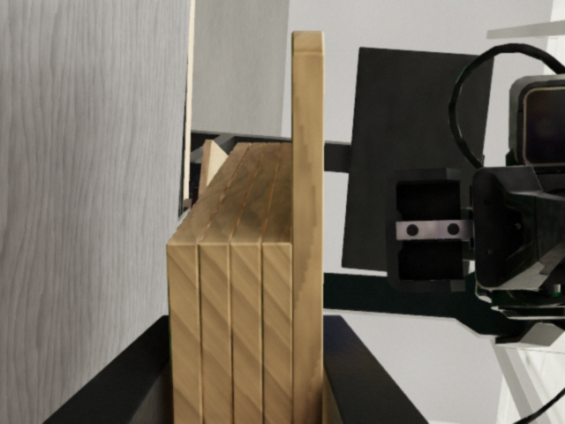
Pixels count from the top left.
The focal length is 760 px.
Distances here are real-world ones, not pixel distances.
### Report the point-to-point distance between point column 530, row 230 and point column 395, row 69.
The distance is about 174.9 cm.

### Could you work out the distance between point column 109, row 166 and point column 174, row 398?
Best guess: 12.9 cm.

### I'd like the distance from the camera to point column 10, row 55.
Maybe 15.3 cm.

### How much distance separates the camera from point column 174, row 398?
10.0 cm, roughly.

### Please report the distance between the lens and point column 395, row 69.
Looks like 203.5 cm.

